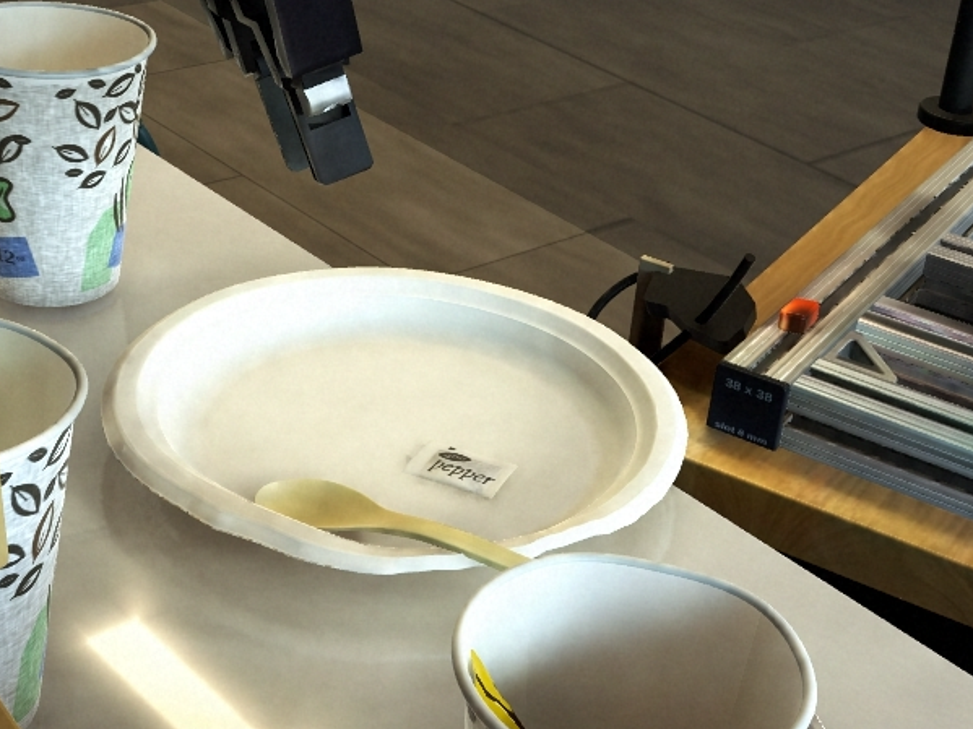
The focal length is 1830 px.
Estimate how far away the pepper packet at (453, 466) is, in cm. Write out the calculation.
Real span ≈ 3.8 cm
Opposite edges: (414, 455), (504, 482)
Span in the image = √((504 - 414)² + (482 - 455)²) = 94 px
Depth = focal length · real span / span in the image = 1830 · 3.8 / 94 = 74.0 cm
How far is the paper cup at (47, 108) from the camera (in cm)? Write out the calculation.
Real span ≈ 13.4 cm
Opposite edges: (47, 1), (47, 306)
Span in the image = 306 - 1 = 305 px
Depth = focal length · real span / span in the image = 1830 · 13.4 / 305 = 80.4 cm
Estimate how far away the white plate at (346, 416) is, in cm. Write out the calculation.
Real span ≈ 22.3 cm
Opposite edges: (102, 421), (686, 421)
Span in the image = 686 - 102 = 584 px
Depth = focal length · real span / span in the image = 1830 · 22.3 / 584 = 69.9 cm
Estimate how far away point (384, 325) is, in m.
0.800
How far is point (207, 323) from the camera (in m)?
0.756
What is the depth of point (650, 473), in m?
0.683
